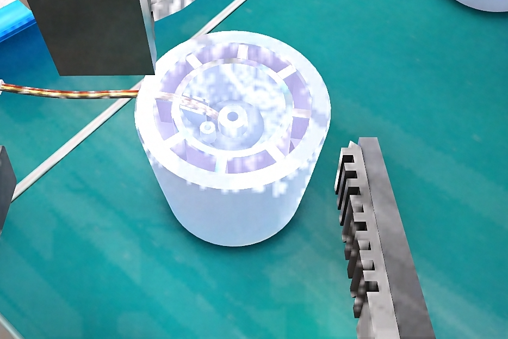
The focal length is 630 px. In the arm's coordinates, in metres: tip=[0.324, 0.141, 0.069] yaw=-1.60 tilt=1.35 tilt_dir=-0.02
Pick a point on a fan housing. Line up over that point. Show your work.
Fan housing: pixel (244, 91)
Spot straight below the gripper: (201, 307)
Gap right in the picture ≈ 0.014 m
Gap up in the picture ≈ 0.057 m
Picture right, in the arm's axes = (cos(yaw), sin(yaw)) = (cos(-1.60), sin(-1.60)) = (-0.029, -1.000)
Picture up, in the arm's axes = (-sin(yaw), cos(yaw)) = (1.000, -0.029)
Move = gap right × picture right + gap up × picture up = 0.014 × (-0.029, -1.000) + 0.057 × (1.000, -0.029) = (0.057, -0.016) m
New position = tip + move = (0.324, 0.141) + (0.057, -0.016) = (0.381, 0.125) m
Distance to move = √(0.057² + (-0.016)²) = 0.059 m
Lined up before moving (within 0.02 m)? 0.059 ≥ 0.02, so no
